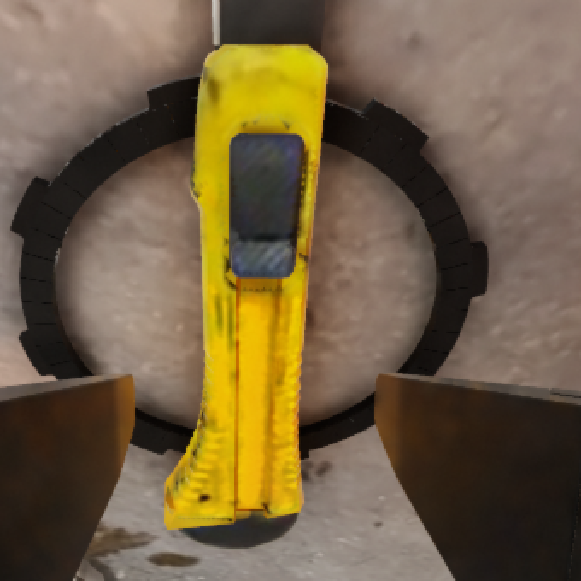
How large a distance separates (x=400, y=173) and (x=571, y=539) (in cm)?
7.6

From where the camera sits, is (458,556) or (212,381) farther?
(212,381)

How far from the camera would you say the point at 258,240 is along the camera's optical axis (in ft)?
0.325

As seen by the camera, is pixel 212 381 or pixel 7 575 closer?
pixel 7 575

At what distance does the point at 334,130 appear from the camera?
10.4 cm

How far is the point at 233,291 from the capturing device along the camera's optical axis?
0.109 m

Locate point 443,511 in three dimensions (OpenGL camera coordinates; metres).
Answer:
(0.021, -0.031, -0.077)

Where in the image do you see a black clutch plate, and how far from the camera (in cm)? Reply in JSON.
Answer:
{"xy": [33, 214], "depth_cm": 10.7}

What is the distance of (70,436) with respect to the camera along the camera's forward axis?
0.066 meters

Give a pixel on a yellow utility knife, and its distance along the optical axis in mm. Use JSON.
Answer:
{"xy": [270, 257], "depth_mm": 99}

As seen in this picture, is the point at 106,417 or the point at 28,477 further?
the point at 106,417

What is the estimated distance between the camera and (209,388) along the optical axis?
12.7 cm

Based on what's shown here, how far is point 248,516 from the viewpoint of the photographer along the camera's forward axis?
15.9 cm

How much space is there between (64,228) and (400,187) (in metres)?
0.077

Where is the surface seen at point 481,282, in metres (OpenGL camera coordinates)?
(0.047, 0.002, -0.132)

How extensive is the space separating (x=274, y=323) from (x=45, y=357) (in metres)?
0.065

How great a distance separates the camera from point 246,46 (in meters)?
0.084

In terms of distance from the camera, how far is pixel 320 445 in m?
0.162

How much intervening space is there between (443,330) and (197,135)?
0.279ft
